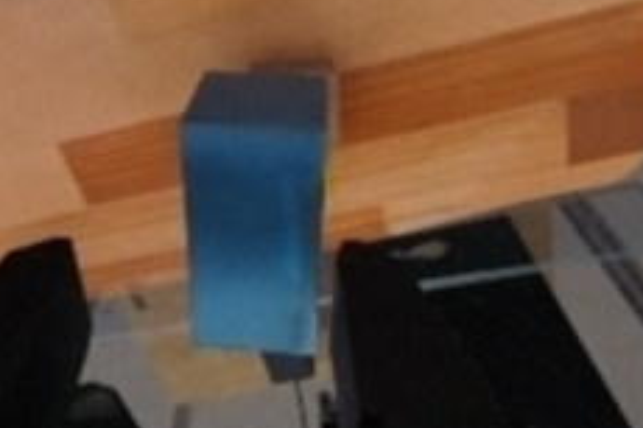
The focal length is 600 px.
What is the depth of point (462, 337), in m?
0.527
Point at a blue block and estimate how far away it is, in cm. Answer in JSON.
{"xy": [250, 239], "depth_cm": 12.5}
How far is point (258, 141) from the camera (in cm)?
11.4
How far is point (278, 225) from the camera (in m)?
0.123
